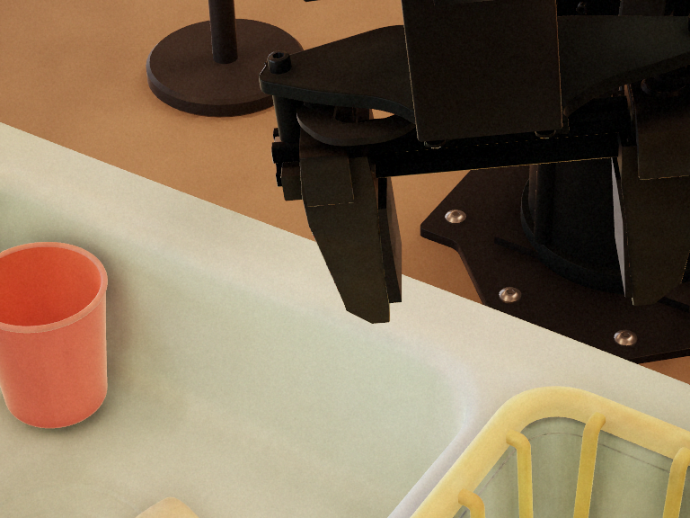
[request] What's the camera depth reading for the yellow dish rack at pixel [446, 491]?
[reply] 0.428 m, roughly.
[request] Compare the depth of the spot at pixel [309, 4] and the spot at pixel [190, 307]; which is closer to the camera?
[reply] The spot at pixel [190, 307] is in front.
[request] what is distance of the spot at pixel [17, 379] to the camera
[reply] Roughly 0.525 m.
[request] Hey, which is nearer the camera, the spot at pixel [240, 144] or the spot at pixel [541, 443]?
[reply] It looks like the spot at pixel [541, 443] is nearer.
[request] From the camera's point of view, is the spot at pixel [523, 7] more than 0.7 m away? True or false?
[reply] false
[request] Say how far the yellow dish rack at pixel [446, 491] is from the spot at pixel [190, 307].
[reply] 0.132 m or so.
